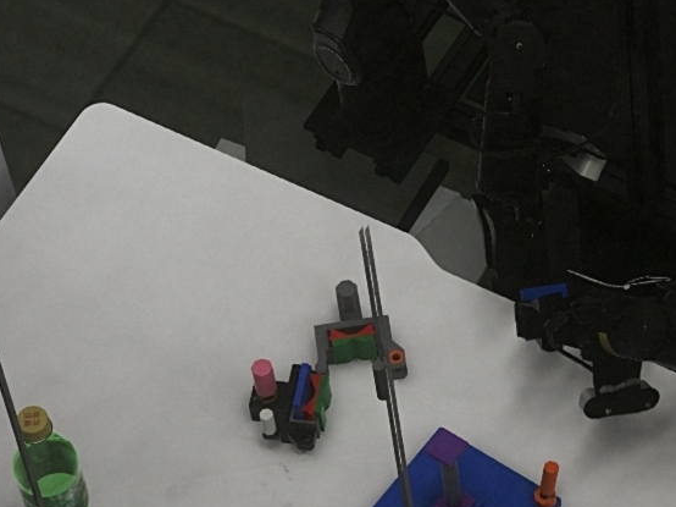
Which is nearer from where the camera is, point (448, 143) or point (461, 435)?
point (461, 435)

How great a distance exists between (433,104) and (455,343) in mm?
284

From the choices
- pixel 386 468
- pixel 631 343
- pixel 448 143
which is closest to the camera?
pixel 631 343

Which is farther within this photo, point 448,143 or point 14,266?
point 448,143

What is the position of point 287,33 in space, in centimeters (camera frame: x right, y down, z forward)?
(-6.7, -28.9, 492.0)

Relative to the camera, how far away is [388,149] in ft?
12.60

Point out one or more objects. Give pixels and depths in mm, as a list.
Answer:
- long purple-ended rod [459,503]: 3569 mm

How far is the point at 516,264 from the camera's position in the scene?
359.2 centimetres

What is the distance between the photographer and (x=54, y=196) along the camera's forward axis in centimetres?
387.6

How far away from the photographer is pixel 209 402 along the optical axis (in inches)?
146.23

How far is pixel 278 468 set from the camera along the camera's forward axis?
3663 millimetres

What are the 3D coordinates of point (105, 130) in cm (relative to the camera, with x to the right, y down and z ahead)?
(-24.4, -12.9, 391.8)

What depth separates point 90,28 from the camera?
4.96 m

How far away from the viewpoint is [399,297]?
12.346 feet

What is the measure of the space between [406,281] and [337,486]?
247 millimetres

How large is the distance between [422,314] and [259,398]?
0.19 meters

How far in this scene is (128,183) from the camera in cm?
387.6

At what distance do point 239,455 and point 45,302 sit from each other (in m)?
0.28
